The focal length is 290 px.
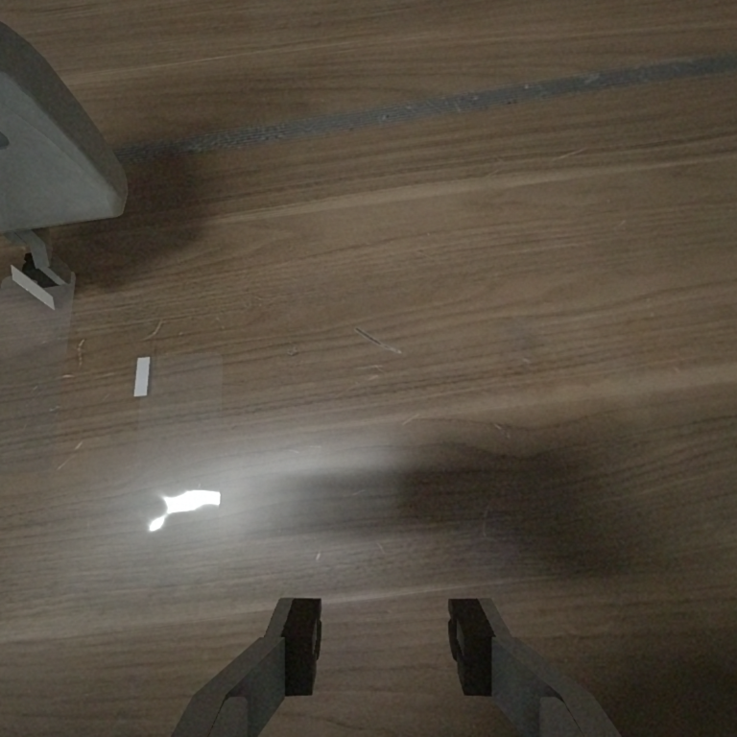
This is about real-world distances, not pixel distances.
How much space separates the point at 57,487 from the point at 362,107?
1.243 ft

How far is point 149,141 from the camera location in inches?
10.05

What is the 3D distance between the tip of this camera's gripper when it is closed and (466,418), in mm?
126

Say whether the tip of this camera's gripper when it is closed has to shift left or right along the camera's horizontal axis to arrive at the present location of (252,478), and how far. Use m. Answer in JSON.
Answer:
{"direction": "left", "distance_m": 0.085}

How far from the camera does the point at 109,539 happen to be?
0.194 metres

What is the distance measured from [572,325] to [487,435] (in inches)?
4.03

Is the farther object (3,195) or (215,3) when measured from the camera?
(215,3)

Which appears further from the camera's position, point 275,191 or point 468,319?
point 275,191

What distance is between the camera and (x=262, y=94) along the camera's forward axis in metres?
0.261

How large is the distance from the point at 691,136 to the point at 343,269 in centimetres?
30.6

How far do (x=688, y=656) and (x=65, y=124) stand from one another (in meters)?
0.436

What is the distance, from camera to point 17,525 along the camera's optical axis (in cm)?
19.7

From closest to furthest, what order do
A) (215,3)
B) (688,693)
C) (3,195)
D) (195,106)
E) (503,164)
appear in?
1. (3,195)
2. (688,693)
3. (503,164)
4. (195,106)
5. (215,3)

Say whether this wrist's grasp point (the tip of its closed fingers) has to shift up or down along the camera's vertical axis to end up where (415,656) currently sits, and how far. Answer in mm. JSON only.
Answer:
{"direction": "down", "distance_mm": 86}

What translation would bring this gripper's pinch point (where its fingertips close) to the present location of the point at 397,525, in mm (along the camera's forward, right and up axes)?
(84, 13, -14)

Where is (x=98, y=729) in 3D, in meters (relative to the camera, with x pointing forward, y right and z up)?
(0.174, -0.161, -0.216)

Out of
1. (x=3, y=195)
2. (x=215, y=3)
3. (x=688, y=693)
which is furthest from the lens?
(x=215, y=3)

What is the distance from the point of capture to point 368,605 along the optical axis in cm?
18.1

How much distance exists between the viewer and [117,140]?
0.257m

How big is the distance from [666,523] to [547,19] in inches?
16.84

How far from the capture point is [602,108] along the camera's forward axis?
24.6 cm

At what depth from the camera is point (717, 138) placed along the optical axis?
237 mm

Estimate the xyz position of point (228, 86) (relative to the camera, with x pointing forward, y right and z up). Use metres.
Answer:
(0.264, -0.127, 0.256)

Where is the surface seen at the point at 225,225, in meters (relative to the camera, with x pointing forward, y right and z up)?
(0.236, -0.116, 0.116)

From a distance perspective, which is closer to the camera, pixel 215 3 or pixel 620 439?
pixel 620 439

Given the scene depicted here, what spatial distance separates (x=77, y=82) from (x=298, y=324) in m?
0.325

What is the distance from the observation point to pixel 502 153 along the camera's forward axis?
241mm
